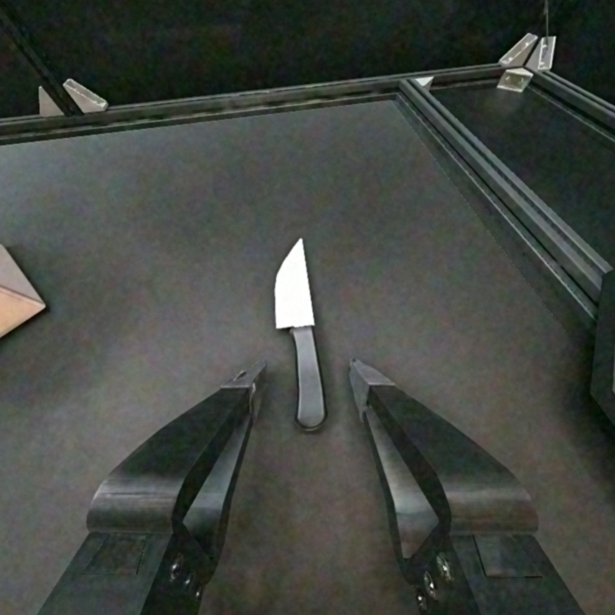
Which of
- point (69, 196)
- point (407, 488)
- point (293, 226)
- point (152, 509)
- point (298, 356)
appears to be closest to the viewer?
point (152, 509)

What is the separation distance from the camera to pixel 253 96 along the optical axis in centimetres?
27.4

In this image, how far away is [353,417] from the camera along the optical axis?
120mm

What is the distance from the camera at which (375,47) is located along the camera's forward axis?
0.878 feet

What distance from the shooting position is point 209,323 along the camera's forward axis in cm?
15.0

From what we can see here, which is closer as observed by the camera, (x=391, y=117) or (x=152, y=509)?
(x=152, y=509)

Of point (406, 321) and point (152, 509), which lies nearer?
point (152, 509)

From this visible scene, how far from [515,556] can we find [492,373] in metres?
0.105

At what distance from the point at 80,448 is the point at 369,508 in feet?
0.502

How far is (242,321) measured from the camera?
0.150 m

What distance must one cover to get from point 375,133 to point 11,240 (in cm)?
38.2

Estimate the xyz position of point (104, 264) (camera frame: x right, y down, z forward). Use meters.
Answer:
(-0.165, -0.035, 0.177)

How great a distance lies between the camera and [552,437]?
0.371ft

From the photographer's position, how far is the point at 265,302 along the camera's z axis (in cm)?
15.6

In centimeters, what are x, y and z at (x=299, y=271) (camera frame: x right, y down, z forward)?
(-0.6, -2.7, 16.0)

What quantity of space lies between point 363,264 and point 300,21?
0.988 ft

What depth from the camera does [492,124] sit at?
26.0 centimetres
